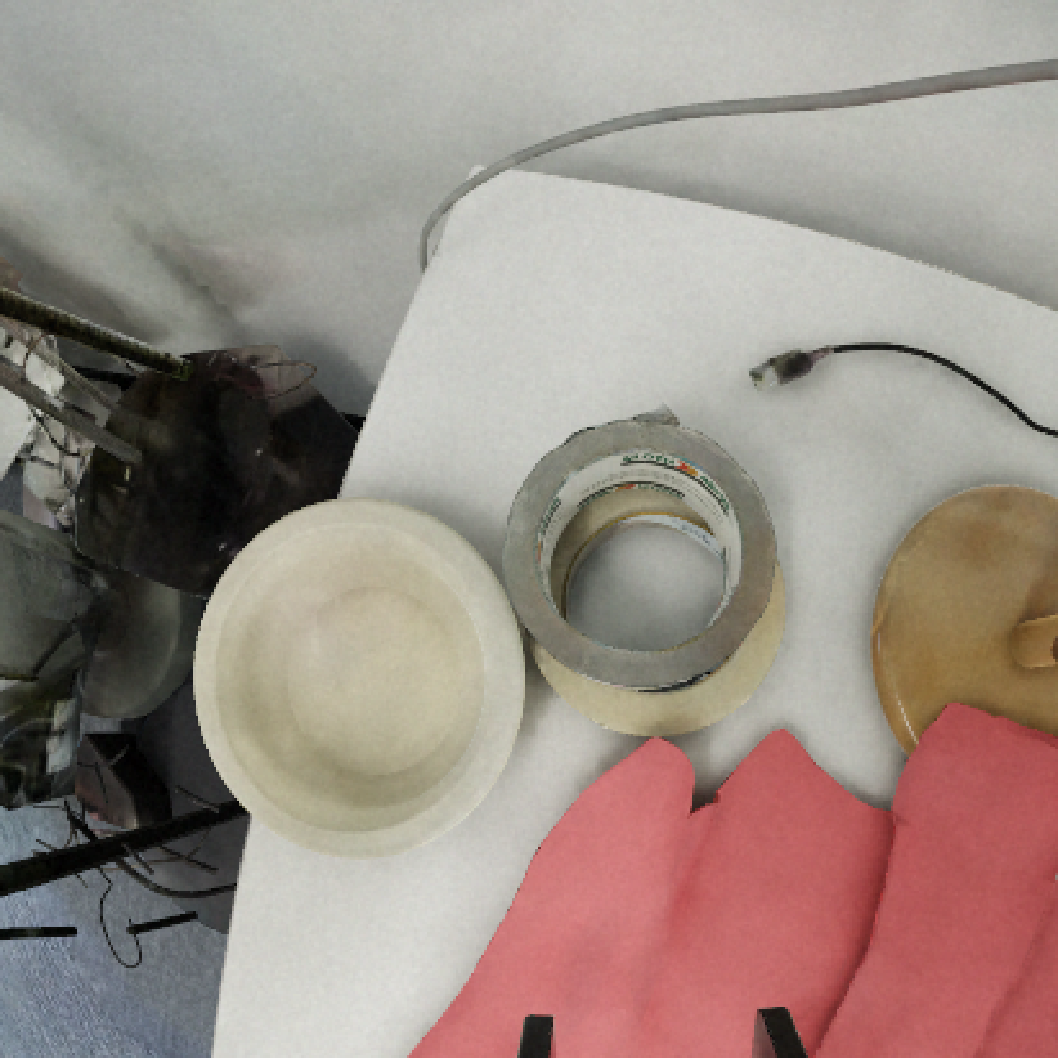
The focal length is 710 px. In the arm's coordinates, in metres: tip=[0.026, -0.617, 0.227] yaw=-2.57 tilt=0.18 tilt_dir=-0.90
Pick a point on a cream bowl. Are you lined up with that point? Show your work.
Cream bowl: at (405, 639)
Going straight down, the gripper lands at: (641, 887)
Gap right in the picture ≈ -0.110 m
Gap up in the picture ≈ 0.108 m
Picture right, in the arm's axes = (cos(yaw), sin(yaw)) = (cos(-2.57), sin(-2.57)) = (-0.841, -0.541)
Picture up, in the arm's axes = (-sin(yaw), cos(yaw)) = (0.541, -0.841)
Move = gap right * picture right + gap up * picture up = -0.110 * (-0.841, -0.541) + 0.108 * (0.541, -0.841) = (0.151, -0.031) m
Goal = tip + move = (0.026, -0.617) + (0.151, -0.031) = (0.177, -0.648) m
Distance to move = sqrt(0.151^2 + (-0.031)^2) = 0.154 m
Lined up (within 0.02 m)? 0.154 >= 0.02, so no
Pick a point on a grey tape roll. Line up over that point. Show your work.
Grey tape roll: at (590, 469)
Going straight down, the gripper lands at: (641, 887)
Gap right in the picture ≈ -0.019 m
Gap up in the picture ≈ 0.169 m
Picture right, in the arm's axes = (cos(yaw), sin(yaw)) = (cos(-2.57), sin(-2.57)) = (-0.841, -0.541)
Picture up, in the arm's axes = (-sin(yaw), cos(yaw)) = (0.541, -0.841)
Move = gap right * picture right + gap up * picture up = -0.019 * (-0.841, -0.541) + 0.169 * (0.541, -0.841) = (0.107, -0.132) m
Goal = tip + move = (0.026, -0.617) + (0.107, -0.132) = (0.133, -0.749) m
Distance to move = sqrt(0.107^2 + (-0.132)^2) = 0.170 m
Already lined up (within 0.02 m)? 0.170 >= 0.02, so no
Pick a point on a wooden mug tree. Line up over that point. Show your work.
Wooden mug tree: at (1025, 611)
Going straight down, the gripper lands at: (641, 887)
Gap right in the picture ≈ 0.194 m
Gap up in the picture ≈ 0.115 m
Picture right, in the arm's axes = (cos(yaw), sin(yaw)) = (cos(-2.57), sin(-2.57)) = (-0.841, -0.541)
Picture up, in the arm's axes = (-sin(yaw), cos(yaw)) = (0.541, -0.841)
Move = gap right * picture right + gap up * picture up = 0.194 * (-0.841, -0.541) + 0.115 * (0.541, -0.841) = (-0.101, -0.202) m
Goal = tip + move = (0.026, -0.617) + (-0.101, -0.202) = (-0.075, -0.819) m
Distance to move = sqrt((-0.101)^2 + (-0.202)^2) = 0.226 m
Already lined up (within 0.02 m)? 0.226 >= 0.02, so no
